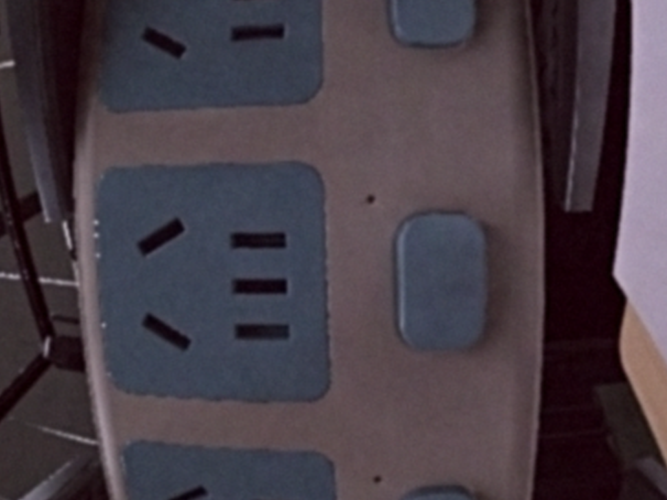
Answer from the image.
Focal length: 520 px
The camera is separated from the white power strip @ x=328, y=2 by 66 mm.
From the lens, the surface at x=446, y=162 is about 68 mm away.
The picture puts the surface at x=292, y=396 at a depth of 72 mm.
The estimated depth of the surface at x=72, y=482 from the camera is 79 mm.
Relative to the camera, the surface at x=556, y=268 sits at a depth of 1482 mm.
